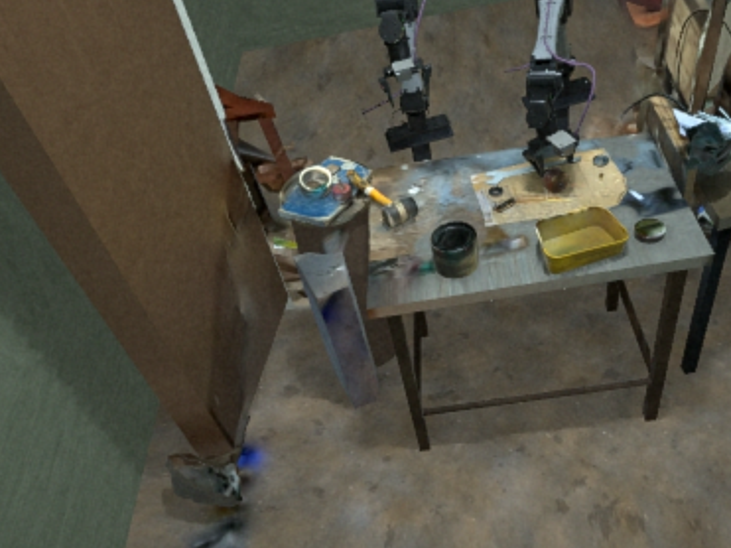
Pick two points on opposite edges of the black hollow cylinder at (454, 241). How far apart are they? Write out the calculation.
Real size: about 15.2 cm
Edge pixels: (454, 220), (454, 277)
Size in pixels = 277 - 220 = 57 px
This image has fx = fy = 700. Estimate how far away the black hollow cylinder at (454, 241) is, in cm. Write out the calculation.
Distance from the camera = focal length * real size / size in pixels = 700 * 15.2 / 57 = 186.7 cm
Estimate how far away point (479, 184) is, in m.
2.07
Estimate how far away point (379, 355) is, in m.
2.64
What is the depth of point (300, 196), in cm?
220.9
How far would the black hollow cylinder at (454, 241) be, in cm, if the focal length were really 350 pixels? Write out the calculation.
Distance from the camera = focal length * real size / size in pixels = 350 * 15.2 / 57 = 93.3 cm
